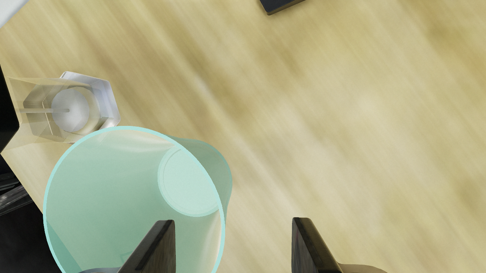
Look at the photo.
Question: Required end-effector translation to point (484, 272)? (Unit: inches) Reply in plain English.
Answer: You'd move 5.7 inches to the right, 1.9 inches down and 2.5 inches forward.

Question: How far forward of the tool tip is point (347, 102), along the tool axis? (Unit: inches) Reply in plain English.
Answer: 3.1 inches along the approach axis.

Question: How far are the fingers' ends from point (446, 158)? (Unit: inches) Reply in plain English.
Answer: The fingertips are 5.5 inches from point (446, 158).

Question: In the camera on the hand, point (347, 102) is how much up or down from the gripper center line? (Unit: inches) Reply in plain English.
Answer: Looks like 2.0 inches up.

